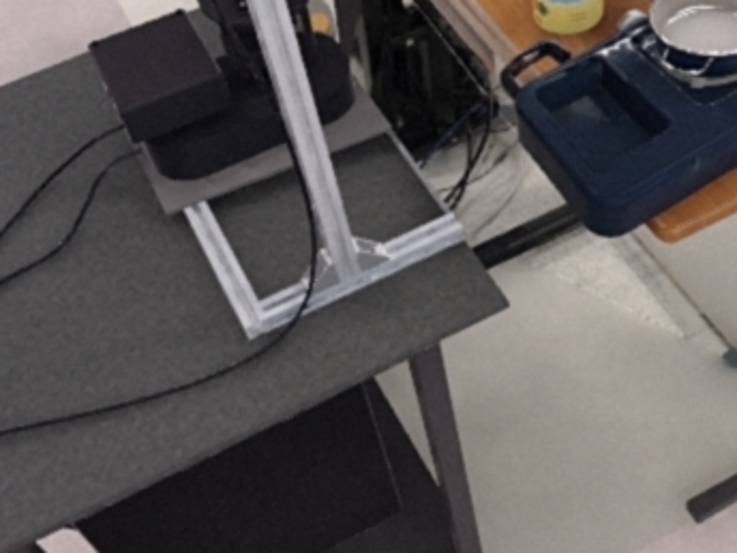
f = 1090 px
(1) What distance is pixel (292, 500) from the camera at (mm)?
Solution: Pixel (292, 500) is at a depth of 1154 mm.
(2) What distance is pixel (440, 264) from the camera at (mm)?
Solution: Pixel (440, 264) is at a depth of 906 mm.
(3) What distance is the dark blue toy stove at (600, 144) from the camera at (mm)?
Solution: The dark blue toy stove at (600, 144) is at a depth of 890 mm.
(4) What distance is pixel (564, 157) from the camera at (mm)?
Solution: Pixel (564, 157) is at a depth of 845 mm.
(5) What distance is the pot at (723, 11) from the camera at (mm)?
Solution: The pot at (723, 11) is at a depth of 903 mm.
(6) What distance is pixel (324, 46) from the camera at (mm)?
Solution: Pixel (324, 46) is at a depth of 1023 mm.
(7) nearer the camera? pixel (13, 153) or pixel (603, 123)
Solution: In this photo, of pixel (13, 153) and pixel (603, 123), the one closer to the camera is pixel (603, 123).
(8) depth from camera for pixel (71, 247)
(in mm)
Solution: From the viewpoint of this photo, pixel (71, 247) is 988 mm away.
